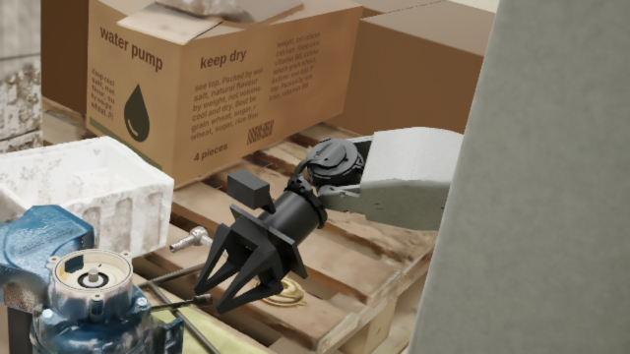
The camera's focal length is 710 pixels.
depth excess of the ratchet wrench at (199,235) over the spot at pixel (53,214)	315 mm
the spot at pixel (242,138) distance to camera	1436 mm
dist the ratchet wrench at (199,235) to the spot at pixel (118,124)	373 mm
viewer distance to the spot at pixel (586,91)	257 mm
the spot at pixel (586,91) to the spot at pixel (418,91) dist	1361 mm
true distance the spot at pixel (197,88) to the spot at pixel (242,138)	206 mm
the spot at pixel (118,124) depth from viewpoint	1372 mm
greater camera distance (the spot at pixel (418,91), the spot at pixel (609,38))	The spot at pixel (418,91)
